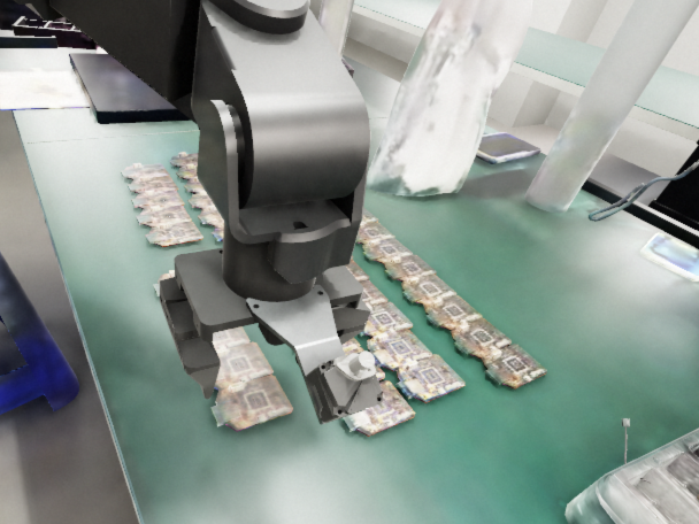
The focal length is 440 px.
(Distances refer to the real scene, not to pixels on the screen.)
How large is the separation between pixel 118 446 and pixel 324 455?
151 millimetres

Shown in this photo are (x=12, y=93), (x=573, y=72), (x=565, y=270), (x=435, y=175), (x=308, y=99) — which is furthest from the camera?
(x=573, y=72)

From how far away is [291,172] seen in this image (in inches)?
7.67

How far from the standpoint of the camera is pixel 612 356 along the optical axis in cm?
49.8

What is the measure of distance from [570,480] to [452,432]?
0.091 metres

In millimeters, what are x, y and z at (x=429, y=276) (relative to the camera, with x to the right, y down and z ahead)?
(85, 21, 534)

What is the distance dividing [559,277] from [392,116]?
299mm

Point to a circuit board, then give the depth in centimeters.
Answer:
(233, 401), 33.0 centimeters

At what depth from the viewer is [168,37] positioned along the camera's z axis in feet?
0.721

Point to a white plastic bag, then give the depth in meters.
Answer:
(476, 47), 0.594 meters

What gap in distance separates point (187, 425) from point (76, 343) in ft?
3.746

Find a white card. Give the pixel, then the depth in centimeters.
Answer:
(35, 81), 78.0 centimeters

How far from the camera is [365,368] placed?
7.46 inches

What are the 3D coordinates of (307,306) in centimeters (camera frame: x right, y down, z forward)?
(-2.6, 2.6, 24.2)

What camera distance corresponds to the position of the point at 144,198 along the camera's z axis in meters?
0.533

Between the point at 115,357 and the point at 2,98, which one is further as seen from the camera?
the point at 2,98

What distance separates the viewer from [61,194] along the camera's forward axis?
1.676 feet

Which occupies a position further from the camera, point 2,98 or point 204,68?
point 2,98

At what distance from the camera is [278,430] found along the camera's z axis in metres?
0.325

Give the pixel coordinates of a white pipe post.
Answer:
(599, 122)

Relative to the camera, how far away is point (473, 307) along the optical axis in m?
0.513
